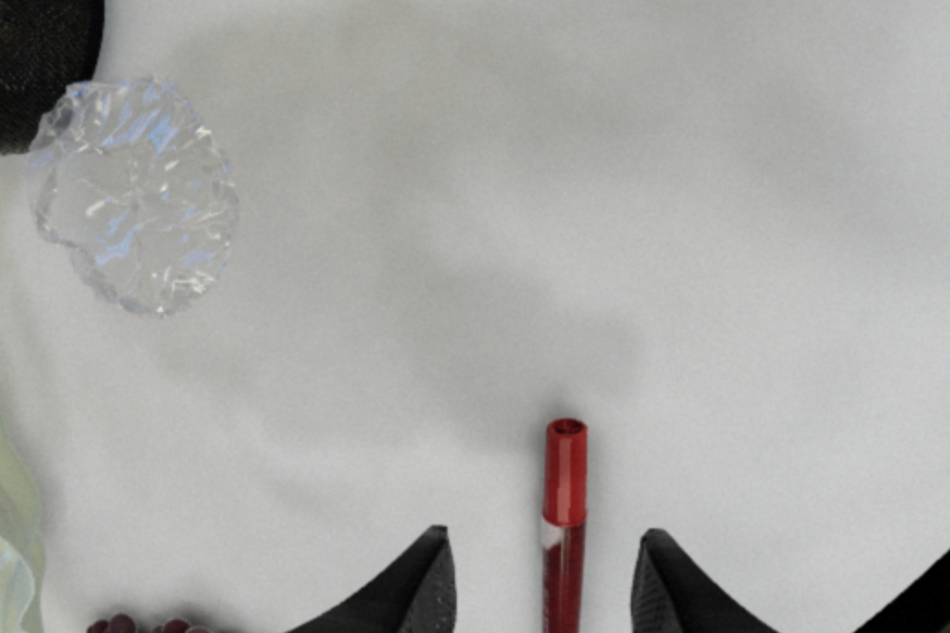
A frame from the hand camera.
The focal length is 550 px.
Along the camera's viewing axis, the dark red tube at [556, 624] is 184 millimetres out.
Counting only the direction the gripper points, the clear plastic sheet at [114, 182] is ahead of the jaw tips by 28 millimetres.
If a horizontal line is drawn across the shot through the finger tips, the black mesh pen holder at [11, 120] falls above it.
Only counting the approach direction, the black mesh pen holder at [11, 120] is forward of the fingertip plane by 13 millimetres.
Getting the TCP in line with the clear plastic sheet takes 126 millimetres to the left and 92 millimetres up.
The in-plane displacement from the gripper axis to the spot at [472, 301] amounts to 22 millimetres to the left and 49 millimetres up.
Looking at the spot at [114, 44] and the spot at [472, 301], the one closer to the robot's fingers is the spot at [472, 301].
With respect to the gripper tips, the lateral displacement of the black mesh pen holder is 165 millimetres to the left.
